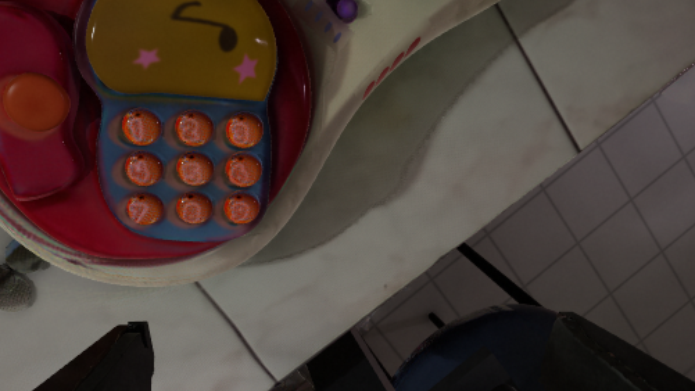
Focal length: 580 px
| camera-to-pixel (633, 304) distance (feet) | 6.1 |
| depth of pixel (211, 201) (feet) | 0.9 |
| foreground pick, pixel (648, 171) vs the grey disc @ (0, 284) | grey disc @ (0, 284) |
